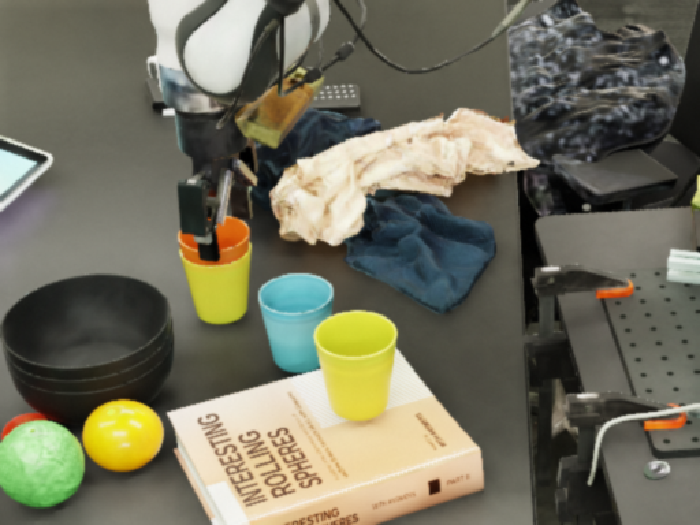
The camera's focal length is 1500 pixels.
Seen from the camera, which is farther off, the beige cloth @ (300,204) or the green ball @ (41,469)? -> the beige cloth
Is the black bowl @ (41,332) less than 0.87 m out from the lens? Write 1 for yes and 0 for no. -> 0
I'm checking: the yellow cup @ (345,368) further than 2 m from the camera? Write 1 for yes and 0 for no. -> 0
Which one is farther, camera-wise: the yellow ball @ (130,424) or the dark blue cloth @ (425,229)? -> the dark blue cloth
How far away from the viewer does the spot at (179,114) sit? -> 1.52 m
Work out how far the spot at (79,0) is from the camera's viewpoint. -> 2.50 m
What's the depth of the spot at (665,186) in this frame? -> 1.96 m
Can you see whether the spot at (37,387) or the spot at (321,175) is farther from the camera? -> the spot at (321,175)
